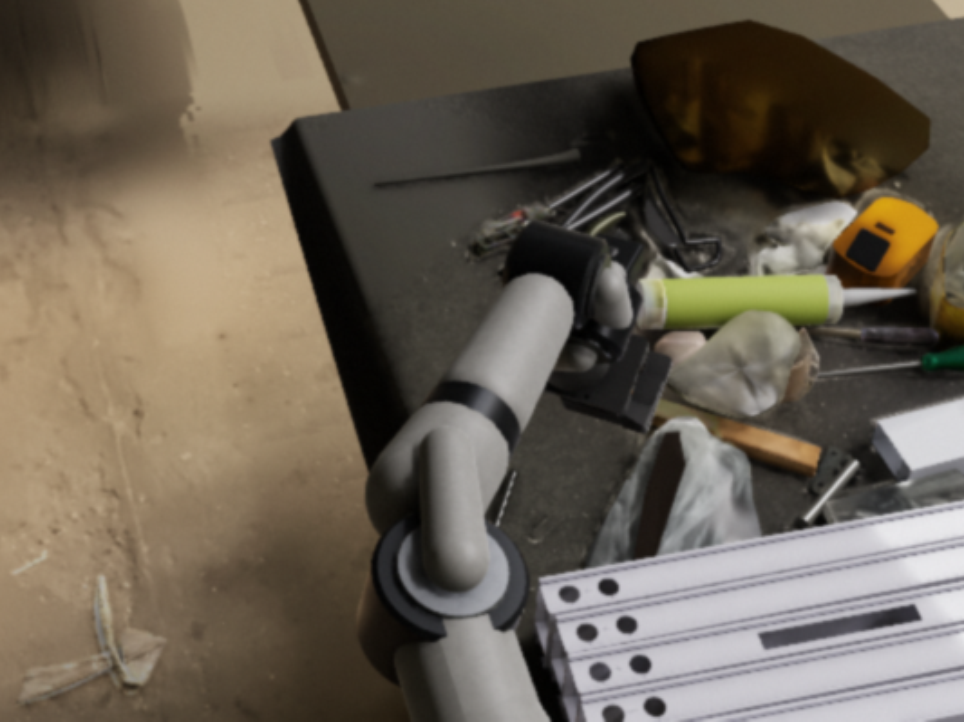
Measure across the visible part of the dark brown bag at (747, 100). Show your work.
Real size ≈ 33.4 cm
Edge pixels: (635, 80), (929, 134)
Apparent size = √((929 − 635)² + (134 − 80)²) = 299 px
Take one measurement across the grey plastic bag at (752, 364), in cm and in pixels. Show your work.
Real size ≈ 8.9 cm
Edge pixels: (700, 347), (788, 376)
Apparent size = √((788 − 700)² + (376 − 347)²) = 93 px
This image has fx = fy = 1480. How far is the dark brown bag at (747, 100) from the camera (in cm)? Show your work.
Distance = focal length × real size / apparent size = 1480 × 33.4 / 299 = 165.3 cm
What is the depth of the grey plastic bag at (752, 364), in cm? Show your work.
Distance = focal length × real size / apparent size = 1480 × 8.9 / 93 = 141.6 cm
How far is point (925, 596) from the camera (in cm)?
121.0
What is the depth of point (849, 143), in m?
1.616
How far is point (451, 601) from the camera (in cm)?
78.7
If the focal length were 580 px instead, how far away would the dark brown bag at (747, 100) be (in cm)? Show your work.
Distance = focal length × real size / apparent size = 580 × 33.4 / 299 = 64.8 cm
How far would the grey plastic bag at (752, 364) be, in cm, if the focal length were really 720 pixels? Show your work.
Distance = focal length × real size / apparent size = 720 × 8.9 / 93 = 68.9 cm
